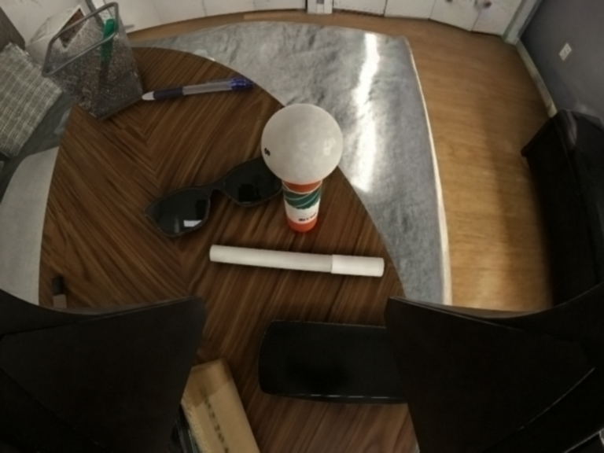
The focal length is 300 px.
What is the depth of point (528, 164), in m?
1.36
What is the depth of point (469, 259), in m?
1.23
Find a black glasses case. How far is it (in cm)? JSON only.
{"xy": [318, 377], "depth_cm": 19.9}
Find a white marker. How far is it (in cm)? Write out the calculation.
Position in the image: (283, 259)
Edges: (210, 253), (331, 264)
Span in pixels = √((331 - 210)² + (264 - 253)²) = 121 px
Physical span ≈ 10.2 cm
Depth = focal length × physical span / span in pixels = 300 × 10.2 / 121 = 25.3 cm
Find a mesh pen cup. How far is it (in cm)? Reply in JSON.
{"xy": [117, 106], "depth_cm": 31.0}
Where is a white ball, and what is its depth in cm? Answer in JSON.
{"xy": [295, 152], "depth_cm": 13.3}
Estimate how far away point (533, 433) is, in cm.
3.1
